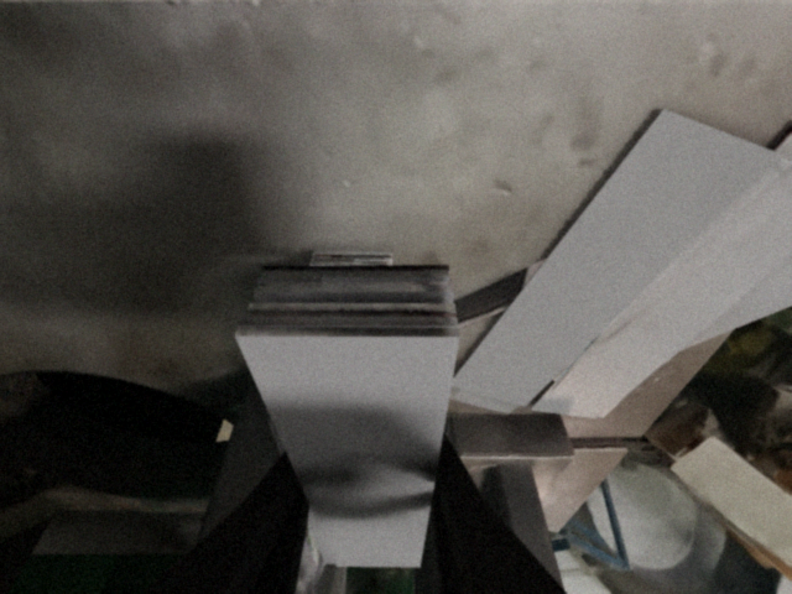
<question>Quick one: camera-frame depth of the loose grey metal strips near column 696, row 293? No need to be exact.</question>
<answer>approx. 19 cm</answer>
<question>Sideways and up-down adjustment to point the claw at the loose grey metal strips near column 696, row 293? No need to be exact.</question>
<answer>right by 16 cm, up by 0 cm</answer>
